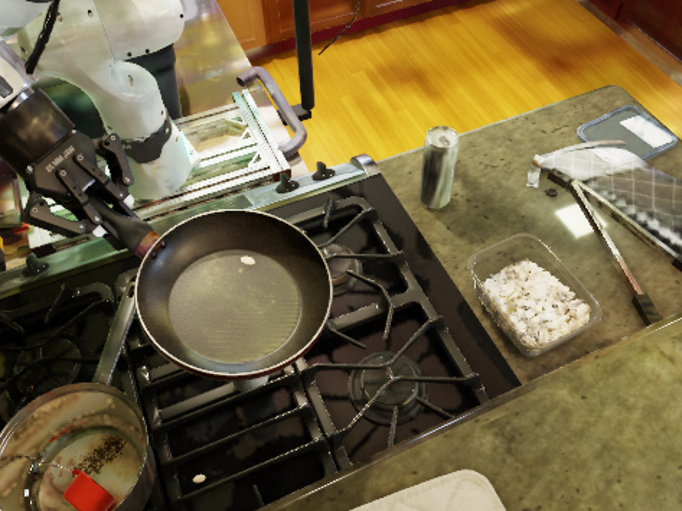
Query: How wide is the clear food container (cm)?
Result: About 13.6cm
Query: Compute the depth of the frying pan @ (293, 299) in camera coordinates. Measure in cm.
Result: About 72.9cm
